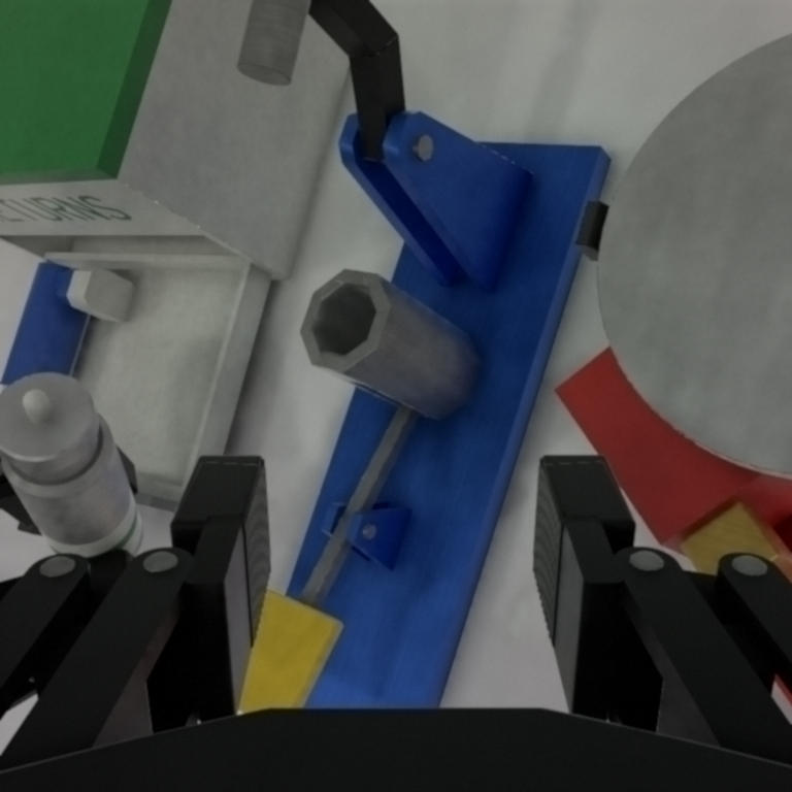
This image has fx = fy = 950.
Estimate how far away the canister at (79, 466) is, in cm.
18.1
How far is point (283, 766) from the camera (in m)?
0.069
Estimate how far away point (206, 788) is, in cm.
6.7
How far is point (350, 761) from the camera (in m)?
0.069
